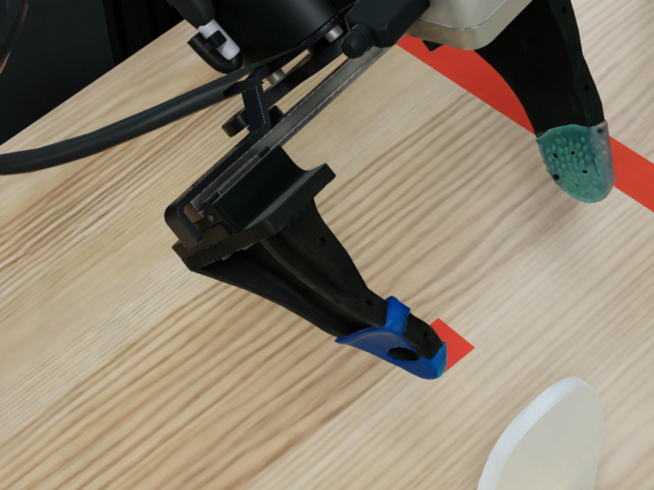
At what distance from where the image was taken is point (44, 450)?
0.71 metres

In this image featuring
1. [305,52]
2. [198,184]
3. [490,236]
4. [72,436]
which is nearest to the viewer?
[198,184]

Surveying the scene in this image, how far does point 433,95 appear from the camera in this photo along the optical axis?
818 millimetres

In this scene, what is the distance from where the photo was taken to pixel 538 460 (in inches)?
24.55

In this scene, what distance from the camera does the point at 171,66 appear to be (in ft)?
2.75

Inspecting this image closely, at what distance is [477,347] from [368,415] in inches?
1.99

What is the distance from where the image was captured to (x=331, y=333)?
24.20 inches

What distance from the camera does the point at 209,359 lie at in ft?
2.41

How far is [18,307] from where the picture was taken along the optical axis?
75.8 cm

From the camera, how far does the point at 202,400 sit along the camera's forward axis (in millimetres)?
723

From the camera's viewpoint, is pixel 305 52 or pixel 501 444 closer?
pixel 501 444

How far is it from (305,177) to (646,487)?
0.631ft

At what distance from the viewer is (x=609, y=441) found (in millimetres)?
700

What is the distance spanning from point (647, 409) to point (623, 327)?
0.126 ft

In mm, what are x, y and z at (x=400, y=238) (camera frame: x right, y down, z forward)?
(29, -3, 768)

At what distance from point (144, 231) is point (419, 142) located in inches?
4.69

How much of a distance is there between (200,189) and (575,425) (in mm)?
147

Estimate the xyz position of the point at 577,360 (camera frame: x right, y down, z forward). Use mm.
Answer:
(93, 43, 724)

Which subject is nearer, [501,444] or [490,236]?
[501,444]

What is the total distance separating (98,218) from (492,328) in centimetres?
16.8

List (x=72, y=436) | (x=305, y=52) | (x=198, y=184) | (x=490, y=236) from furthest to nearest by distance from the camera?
1. (x=305, y=52)
2. (x=490, y=236)
3. (x=72, y=436)
4. (x=198, y=184)

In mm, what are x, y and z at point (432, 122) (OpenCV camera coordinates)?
(44, -51, 808)

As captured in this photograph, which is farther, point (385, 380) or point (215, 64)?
point (385, 380)
